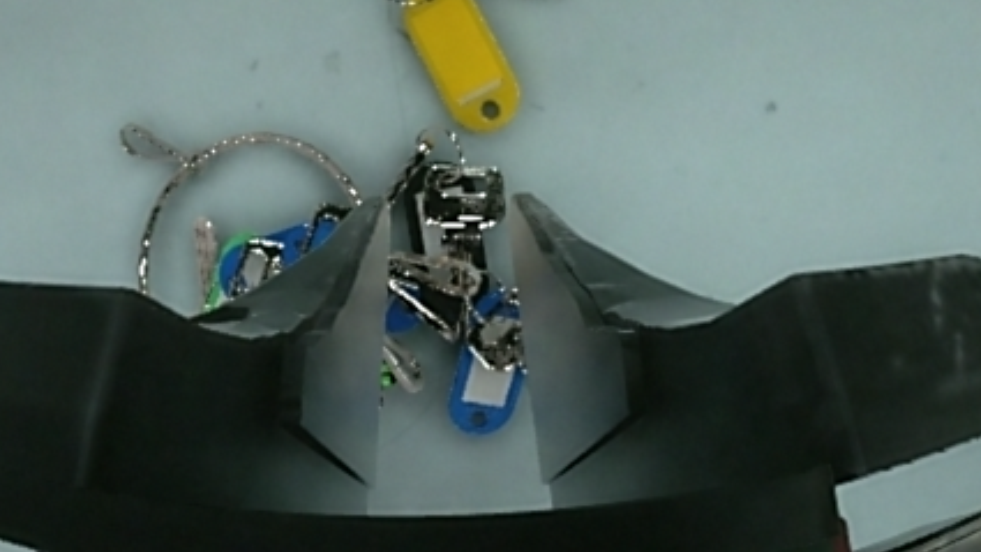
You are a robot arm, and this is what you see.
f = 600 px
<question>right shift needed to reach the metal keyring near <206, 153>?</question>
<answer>no</answer>
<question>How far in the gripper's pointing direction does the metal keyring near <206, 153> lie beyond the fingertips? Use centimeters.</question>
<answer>Looks like 3.9 centimeters.</answer>
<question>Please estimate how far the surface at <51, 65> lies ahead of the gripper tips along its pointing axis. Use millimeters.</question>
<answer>80 millimeters forward.</answer>
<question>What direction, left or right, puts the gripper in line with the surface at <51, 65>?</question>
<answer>That's left.</answer>
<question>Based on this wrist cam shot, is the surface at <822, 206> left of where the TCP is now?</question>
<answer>no</answer>
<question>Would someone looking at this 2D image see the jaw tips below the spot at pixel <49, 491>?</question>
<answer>No.</answer>
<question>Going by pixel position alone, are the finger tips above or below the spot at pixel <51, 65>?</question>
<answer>The finger tips appear below the spot at pixel <51, 65> in the photo.</answer>
